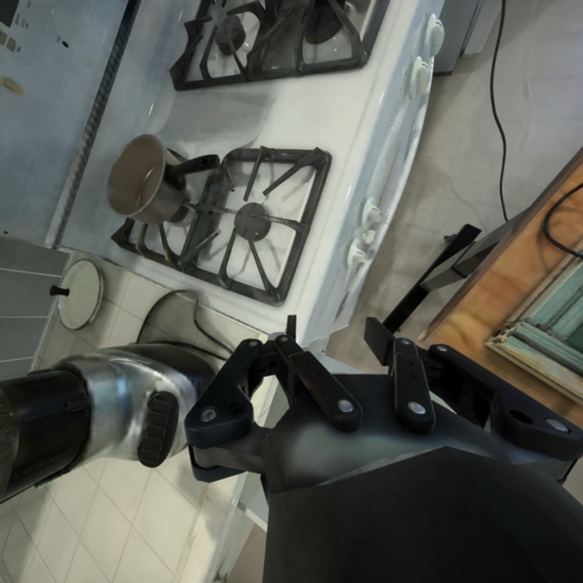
From the lens, the burner grate seen at (320, 163) is about 12.2 inches away.
The depth at the small pan seen at (155, 184) is 16.4 inches.
From the camera, pixel (315, 344) is more distant than pixel (101, 292) by 10.7 inches.
Going straight from the burner grate seen at (320, 163) to the small pan seen at (155, 184) covers 13.9 inches.
Pixel (234, 508) has a depth from the camera of 12.8 inches.
